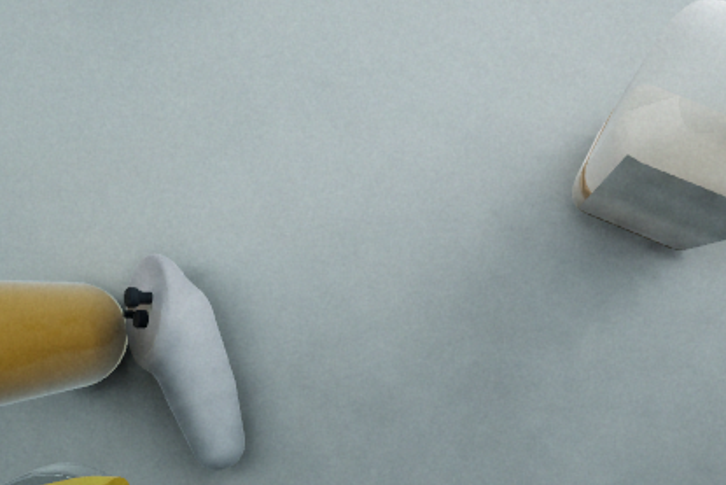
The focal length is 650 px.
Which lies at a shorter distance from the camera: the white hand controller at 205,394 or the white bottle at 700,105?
The white bottle is closer.
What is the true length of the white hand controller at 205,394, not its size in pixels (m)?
Estimated 0.132 m.
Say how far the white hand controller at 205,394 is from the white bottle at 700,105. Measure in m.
My estimate is 0.298 m.
